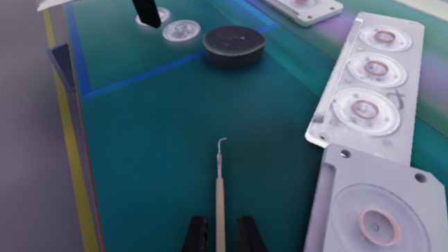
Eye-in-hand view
Distance between end-effector fingertips and the rectangular plate located at column 368, row 66? Give it in centimeters.
22.7 cm.

What's the distance from the claw tips to the hooked pick? Give it in centimeters.
1.2 cm.

Looking at the gripper, is the clear round disc located at column 169, row 32 off to its left or its right?
Left.

Is the spot at column 162, row 181 on the left or right of the gripper as seen in the photo?
Left.

